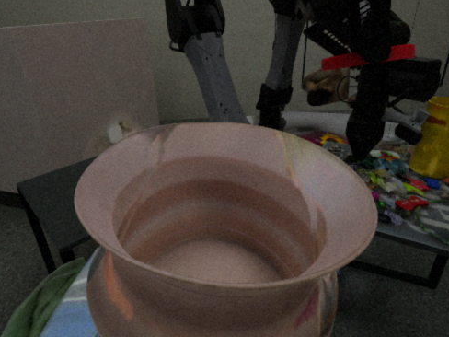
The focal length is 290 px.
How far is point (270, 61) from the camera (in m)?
2.05
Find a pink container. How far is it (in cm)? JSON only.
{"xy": [166, 286], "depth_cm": 13.8}
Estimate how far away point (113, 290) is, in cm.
16.5
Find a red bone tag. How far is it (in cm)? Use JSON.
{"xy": [406, 204], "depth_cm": 52.6}
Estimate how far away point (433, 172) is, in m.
0.61
